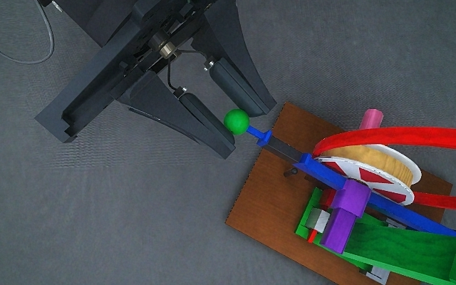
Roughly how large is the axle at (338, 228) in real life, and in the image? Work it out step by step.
Actual span ~ 2.9 cm
Opposite edges: (330, 249), (346, 210)
Span in the image = sqrt((346 - 330)**2 + (249 - 210)**2) = 42 px
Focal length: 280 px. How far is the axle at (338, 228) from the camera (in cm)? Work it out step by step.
Depth = focal length * actual span / span in the image = 280 * 2.9 / 42 = 19.3 cm
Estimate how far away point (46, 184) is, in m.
0.258
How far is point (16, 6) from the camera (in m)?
0.294
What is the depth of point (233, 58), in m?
0.174
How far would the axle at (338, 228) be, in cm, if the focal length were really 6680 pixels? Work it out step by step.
Depth = focal length * actual span / span in the image = 6680 * 2.9 / 42 = 461.2 cm
